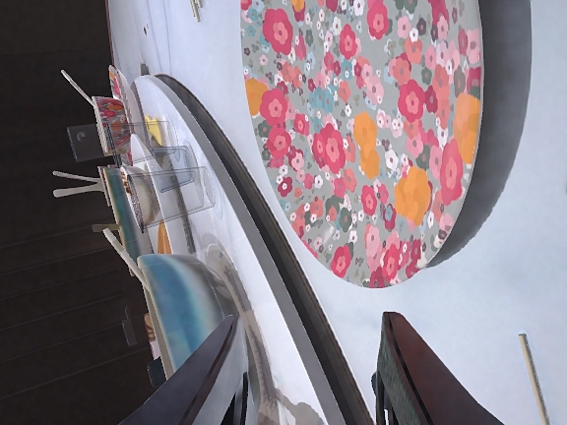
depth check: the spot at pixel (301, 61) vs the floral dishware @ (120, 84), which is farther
floral dishware @ (120, 84)
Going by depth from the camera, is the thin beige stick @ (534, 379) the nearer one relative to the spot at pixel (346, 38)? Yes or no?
yes
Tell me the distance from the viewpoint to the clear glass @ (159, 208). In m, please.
0.419
